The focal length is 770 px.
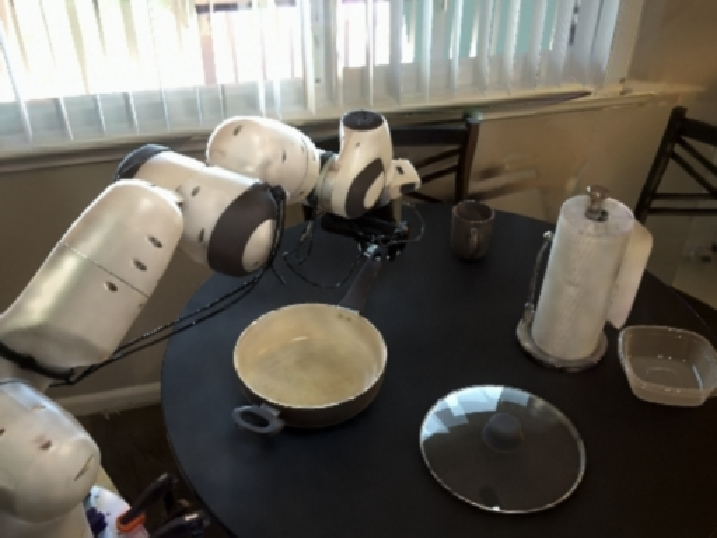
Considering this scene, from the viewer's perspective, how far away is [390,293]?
1.589m

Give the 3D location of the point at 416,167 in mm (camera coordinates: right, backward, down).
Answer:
(151, -2005, -265)

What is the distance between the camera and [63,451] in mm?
725

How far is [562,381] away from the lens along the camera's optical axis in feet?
4.561

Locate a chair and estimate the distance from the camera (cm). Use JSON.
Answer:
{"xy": [681, 128], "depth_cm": 202.3}

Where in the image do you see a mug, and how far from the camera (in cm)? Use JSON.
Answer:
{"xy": [475, 240], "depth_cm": 160.9}

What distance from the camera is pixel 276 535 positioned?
44.24 inches

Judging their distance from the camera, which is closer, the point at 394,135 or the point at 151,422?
the point at 394,135

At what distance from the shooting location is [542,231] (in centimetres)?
178.5

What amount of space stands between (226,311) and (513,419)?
613 mm

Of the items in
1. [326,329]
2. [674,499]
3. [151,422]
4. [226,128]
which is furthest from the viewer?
[151,422]

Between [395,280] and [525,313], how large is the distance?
11.37 inches

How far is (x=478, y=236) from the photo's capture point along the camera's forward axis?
64.46 inches

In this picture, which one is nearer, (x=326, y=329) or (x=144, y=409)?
(x=326, y=329)

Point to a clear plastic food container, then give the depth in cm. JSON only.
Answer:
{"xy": [674, 378], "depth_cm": 139.7}

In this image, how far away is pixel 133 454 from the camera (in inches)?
85.79

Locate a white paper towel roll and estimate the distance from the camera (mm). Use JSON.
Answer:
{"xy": [593, 300], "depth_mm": 1332}

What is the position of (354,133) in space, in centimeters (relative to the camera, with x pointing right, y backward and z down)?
(-0.6, -124.8, -21.9)

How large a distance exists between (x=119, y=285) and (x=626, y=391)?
951mm

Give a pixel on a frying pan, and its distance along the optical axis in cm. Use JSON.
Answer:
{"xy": [319, 381], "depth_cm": 137.2}

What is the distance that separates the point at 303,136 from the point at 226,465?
544mm

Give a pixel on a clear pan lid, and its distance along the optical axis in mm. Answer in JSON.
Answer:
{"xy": [499, 467], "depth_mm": 1198}

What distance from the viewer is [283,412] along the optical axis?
124.4 centimetres
